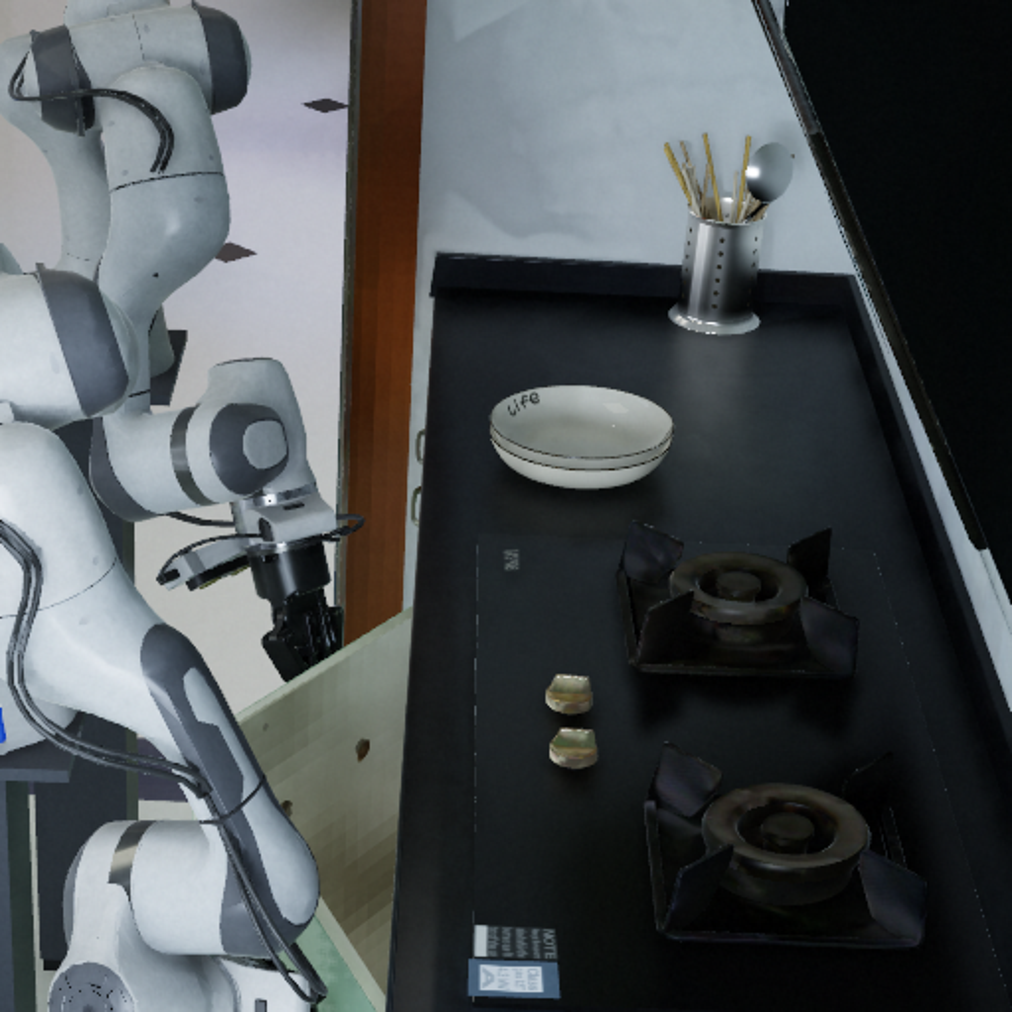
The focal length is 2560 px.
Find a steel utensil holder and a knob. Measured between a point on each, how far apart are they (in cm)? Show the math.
Steel utensil holder: pixel (724, 305), depth ~ 319.1 cm
Knob: pixel (564, 694), depth ~ 231.7 cm
Gap across the image ~ 47.4 cm
Depth gap = 319.1 - 231.7 = 87.4 cm
Straight-line distance = sqrt(gap across the image**2 + depth gap**2) = sqrt(47.4**2 + 87.4**2) = 99.4 cm
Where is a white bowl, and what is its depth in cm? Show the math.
Pixel: (554, 435)
Edges: (492, 426), (674, 426)
Size in the image = 674 - 492 = 182 px
Real size ~ 19.9 cm
Distance = focal length * real size / size in the image = 2560 * 19.9 / 182 = 279.9 cm
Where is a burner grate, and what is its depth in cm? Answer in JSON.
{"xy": [690, 894], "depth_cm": 200.2}
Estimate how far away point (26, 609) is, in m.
1.711
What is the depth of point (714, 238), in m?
3.157
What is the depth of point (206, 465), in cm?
238.5
